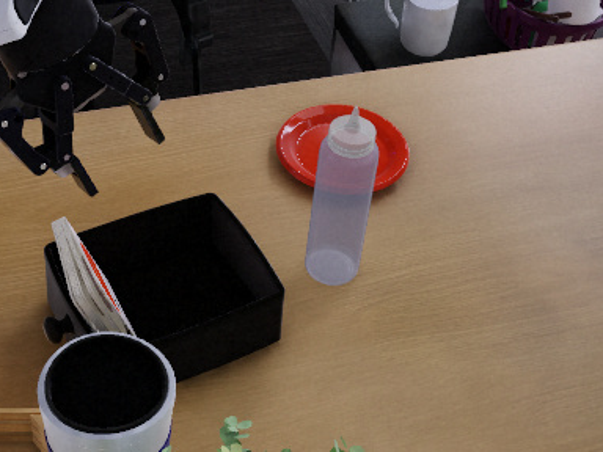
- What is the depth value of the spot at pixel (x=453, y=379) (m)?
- 0.977 meters.
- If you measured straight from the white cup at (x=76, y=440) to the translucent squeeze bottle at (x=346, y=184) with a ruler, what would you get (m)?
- 0.338 meters.
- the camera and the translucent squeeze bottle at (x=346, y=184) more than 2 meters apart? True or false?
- False.
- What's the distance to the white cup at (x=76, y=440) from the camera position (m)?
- 0.715 meters.
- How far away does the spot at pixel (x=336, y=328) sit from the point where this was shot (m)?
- 1.003 meters.
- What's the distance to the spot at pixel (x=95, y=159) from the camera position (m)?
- 1.126 meters.
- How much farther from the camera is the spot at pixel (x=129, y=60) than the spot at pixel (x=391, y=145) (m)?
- 1.201 meters.
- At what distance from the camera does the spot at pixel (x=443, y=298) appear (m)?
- 1.041 meters.
